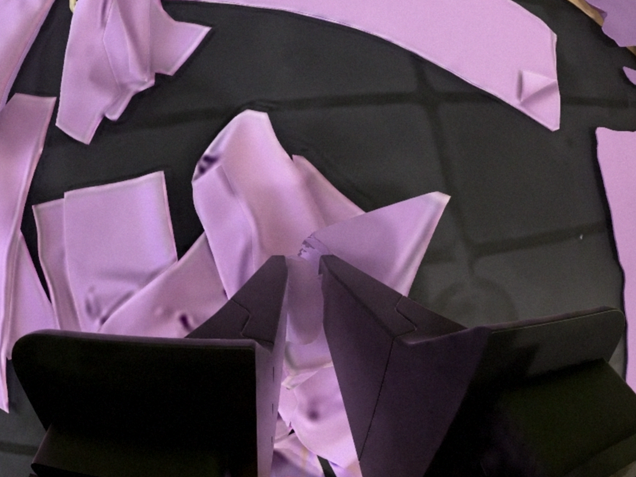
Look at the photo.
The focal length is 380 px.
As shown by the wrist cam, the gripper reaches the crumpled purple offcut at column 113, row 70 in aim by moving up.
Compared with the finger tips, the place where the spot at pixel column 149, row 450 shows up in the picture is lower.
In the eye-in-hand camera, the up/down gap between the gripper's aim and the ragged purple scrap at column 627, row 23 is 0.142 meters up.
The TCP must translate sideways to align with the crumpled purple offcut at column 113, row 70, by 0.091 meters left.
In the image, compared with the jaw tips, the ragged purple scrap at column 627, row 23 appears higher.
